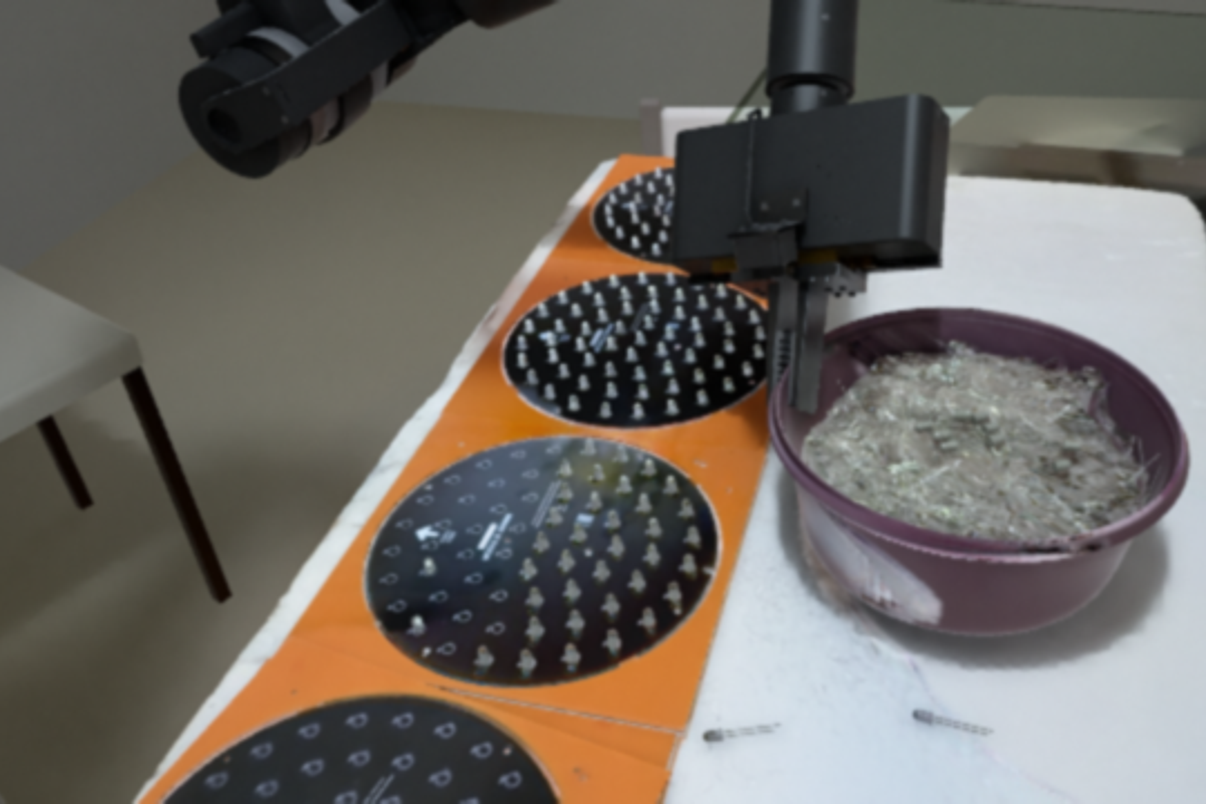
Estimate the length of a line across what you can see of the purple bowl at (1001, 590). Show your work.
Real span ≈ 18.0 cm
Opposite edges: (786, 471), (1188, 471)
Apparent span = 1188 − 786 = 402 px
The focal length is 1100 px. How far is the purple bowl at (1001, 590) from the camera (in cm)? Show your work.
Distance from the camera = focal length × real span / apparent span = 1100 × 18.0 / 402 = 49.3 cm
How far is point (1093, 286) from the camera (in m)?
0.788
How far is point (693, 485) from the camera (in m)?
0.629
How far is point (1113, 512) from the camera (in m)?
0.514
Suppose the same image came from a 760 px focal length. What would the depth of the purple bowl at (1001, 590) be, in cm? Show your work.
Distance from the camera = focal length × real span / apparent span = 760 × 18.0 / 402 = 34.0 cm
